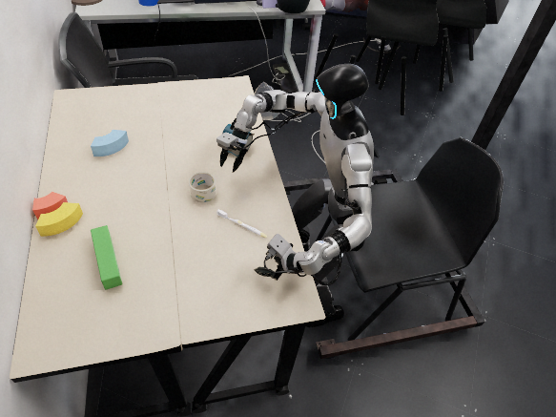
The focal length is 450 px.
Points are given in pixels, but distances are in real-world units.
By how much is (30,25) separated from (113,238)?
898 millimetres

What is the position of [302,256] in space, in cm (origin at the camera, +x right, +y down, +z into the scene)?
(6.7, 12.9, 122.3)

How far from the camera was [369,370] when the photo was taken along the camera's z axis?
1982mm

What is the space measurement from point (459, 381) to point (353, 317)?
527 millimetres

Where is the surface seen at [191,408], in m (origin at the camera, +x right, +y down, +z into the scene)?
(-0.345, 0.796, 1.805)

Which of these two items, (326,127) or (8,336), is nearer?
(8,336)

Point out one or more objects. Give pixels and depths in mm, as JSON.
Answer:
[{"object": "yellow curved block", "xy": [50, 224], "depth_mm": 1360}, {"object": "blue curved block", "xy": [113, 145], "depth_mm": 1625}, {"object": "green block", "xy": [107, 276], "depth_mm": 1257}, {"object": "clear tape roll", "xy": [212, 194], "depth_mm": 1514}]

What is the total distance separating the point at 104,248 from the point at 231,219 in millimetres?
391

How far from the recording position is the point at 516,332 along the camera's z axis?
7.047 feet

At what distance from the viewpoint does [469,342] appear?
2.10 metres

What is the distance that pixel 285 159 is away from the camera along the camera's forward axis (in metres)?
2.84

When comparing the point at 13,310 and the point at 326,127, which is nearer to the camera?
the point at 13,310

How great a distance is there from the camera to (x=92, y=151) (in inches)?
64.90

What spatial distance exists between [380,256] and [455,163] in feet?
1.66

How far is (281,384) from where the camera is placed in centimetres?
179.0

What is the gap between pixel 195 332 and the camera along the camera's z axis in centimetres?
121.7

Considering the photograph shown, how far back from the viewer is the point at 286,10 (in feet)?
8.37

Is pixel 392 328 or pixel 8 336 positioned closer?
pixel 8 336
